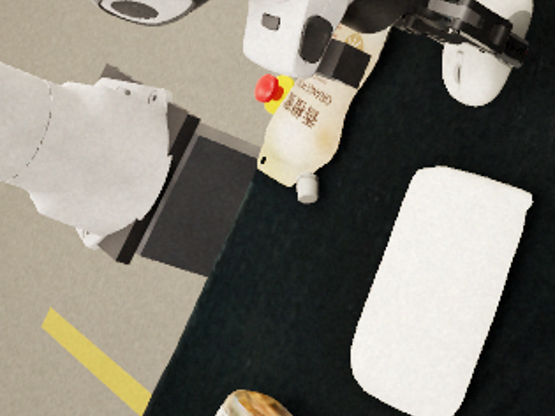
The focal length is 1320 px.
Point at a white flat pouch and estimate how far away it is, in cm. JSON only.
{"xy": [453, 247], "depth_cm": 105.4}
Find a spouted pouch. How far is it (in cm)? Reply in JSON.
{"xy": [293, 159], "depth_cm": 123.9}
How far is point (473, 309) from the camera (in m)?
1.02
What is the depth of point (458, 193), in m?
1.07
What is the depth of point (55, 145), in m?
1.31
